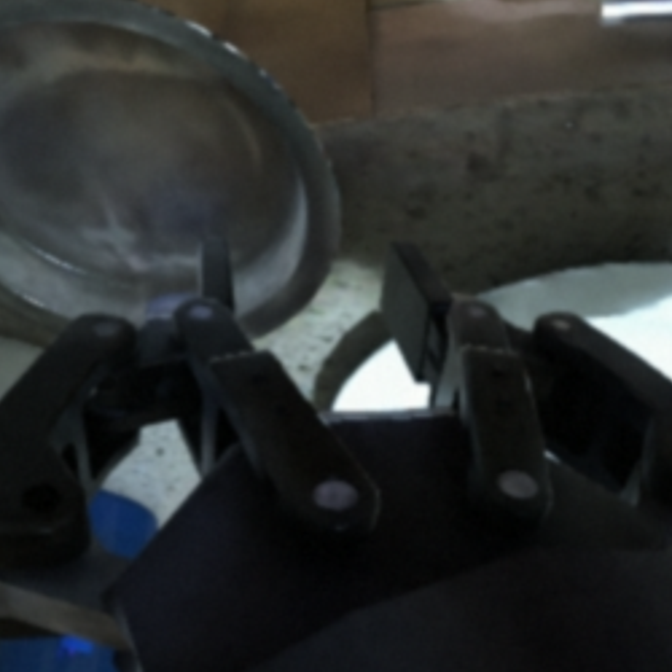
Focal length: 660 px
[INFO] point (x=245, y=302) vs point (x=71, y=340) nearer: point (x=71, y=340)
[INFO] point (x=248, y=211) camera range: 205 mm
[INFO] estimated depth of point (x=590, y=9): 274 mm
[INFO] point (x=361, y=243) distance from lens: 218 mm
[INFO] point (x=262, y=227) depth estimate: 211 mm
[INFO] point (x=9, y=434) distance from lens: 88 mm
